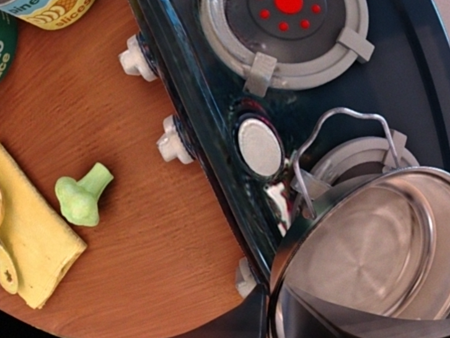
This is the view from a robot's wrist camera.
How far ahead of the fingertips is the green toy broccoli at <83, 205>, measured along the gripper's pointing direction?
Approximately 3.5 cm.
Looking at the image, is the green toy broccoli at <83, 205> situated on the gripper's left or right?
My answer: left.
